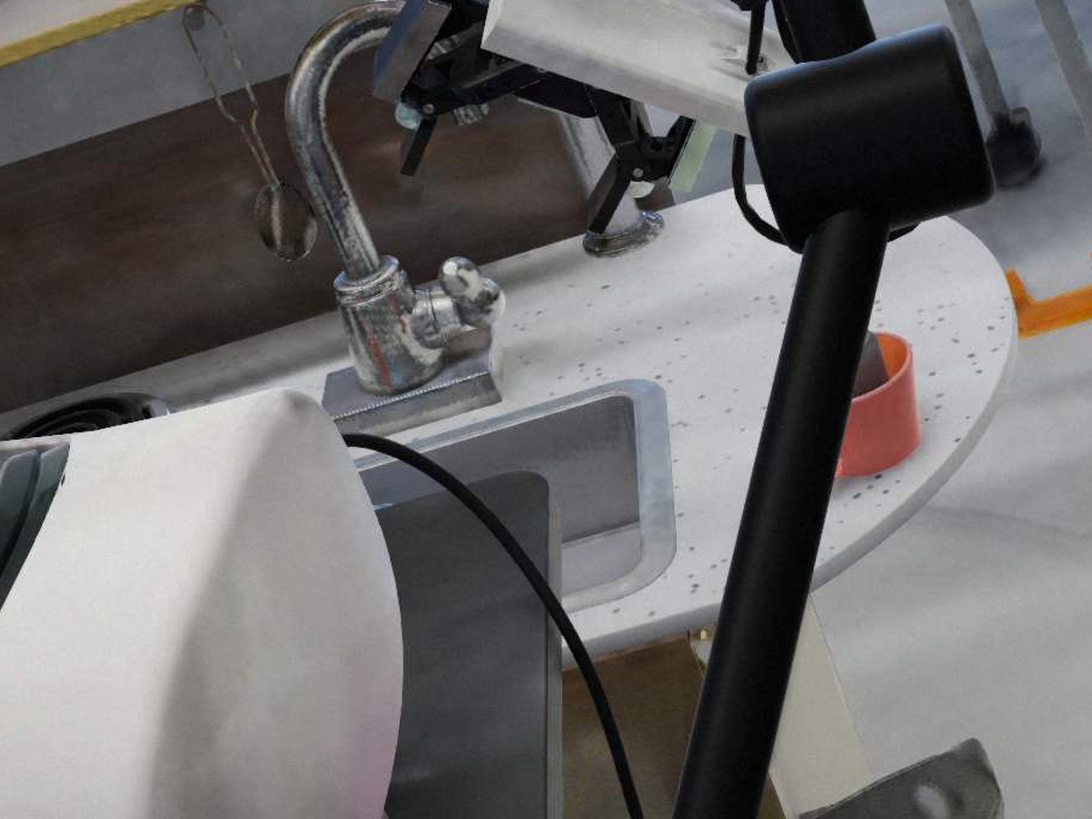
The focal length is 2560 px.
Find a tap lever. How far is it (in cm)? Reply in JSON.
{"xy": [467, 296], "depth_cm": 120.3}
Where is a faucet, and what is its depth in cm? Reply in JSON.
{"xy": [322, 68], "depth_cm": 119.1}
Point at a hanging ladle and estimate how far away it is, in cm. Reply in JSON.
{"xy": [288, 231], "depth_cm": 131.3}
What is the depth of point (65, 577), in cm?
57.3
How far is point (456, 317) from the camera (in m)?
1.239
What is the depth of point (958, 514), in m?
2.057
